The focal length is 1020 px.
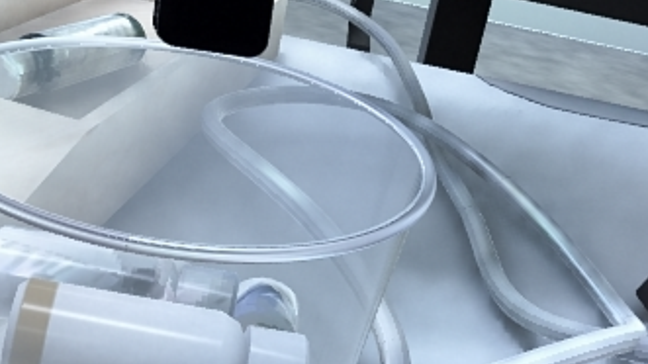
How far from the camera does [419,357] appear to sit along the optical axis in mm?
303

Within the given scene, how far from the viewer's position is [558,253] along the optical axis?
37.8cm

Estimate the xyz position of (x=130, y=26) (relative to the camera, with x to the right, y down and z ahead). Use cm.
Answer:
(-7.7, -6.2, 41.4)

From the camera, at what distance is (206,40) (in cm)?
20.2

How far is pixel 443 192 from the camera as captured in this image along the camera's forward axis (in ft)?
1.377

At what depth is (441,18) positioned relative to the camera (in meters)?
0.955

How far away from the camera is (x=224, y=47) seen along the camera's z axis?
203mm

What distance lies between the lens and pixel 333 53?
56.8cm

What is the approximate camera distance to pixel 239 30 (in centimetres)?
20.2

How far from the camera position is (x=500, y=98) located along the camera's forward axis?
1.812ft
